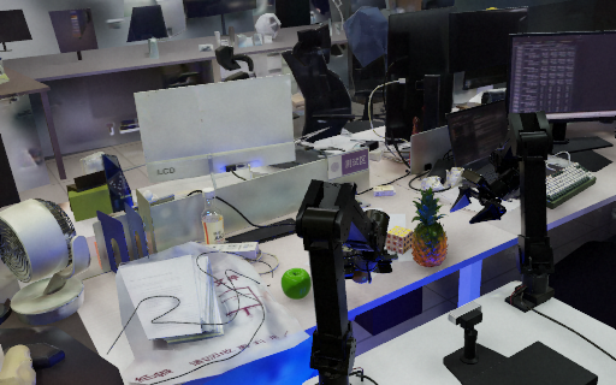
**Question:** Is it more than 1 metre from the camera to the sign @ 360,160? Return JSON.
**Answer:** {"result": true}

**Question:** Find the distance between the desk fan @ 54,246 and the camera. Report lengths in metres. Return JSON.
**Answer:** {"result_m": 1.41}

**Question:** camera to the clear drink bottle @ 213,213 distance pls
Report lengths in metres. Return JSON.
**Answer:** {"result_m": 1.72}

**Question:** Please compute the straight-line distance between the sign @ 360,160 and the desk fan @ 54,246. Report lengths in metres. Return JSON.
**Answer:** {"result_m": 1.08}

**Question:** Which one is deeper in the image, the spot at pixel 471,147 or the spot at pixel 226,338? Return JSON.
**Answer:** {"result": "spot at pixel 471,147"}

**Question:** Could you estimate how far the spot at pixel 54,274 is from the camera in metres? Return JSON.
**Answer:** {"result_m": 1.53}

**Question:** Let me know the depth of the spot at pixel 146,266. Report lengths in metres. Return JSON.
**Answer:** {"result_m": 1.53}

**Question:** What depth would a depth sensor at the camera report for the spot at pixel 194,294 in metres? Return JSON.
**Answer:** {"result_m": 1.42}

